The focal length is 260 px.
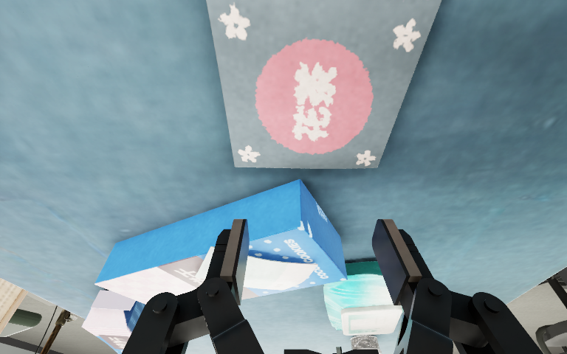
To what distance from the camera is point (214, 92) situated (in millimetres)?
151

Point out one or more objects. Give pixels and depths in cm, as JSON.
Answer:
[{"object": "grey jar", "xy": [369, 342], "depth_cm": 52.5}, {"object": "long brown rod", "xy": [64, 316], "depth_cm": 82.7}]

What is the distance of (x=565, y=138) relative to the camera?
173 mm

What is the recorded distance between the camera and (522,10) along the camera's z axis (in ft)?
0.395

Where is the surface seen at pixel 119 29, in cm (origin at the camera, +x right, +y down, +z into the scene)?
(-8.0, -7.2, 12.7)

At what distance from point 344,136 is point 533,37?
0.335ft

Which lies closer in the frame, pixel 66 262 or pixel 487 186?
pixel 487 186

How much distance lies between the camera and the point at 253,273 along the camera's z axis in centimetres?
20.3

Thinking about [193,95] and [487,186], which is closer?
[193,95]

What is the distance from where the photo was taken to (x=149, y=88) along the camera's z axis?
0.489ft

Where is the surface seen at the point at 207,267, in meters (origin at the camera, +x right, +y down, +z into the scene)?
(-0.059, 0.070, 0.201)

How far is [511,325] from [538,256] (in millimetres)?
290

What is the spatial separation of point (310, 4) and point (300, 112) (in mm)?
50

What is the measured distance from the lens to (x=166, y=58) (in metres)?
0.137

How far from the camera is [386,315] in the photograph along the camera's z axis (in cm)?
30.9

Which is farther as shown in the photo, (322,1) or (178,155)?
(178,155)

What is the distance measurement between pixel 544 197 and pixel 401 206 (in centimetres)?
11.5

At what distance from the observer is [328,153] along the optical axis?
0.161 m
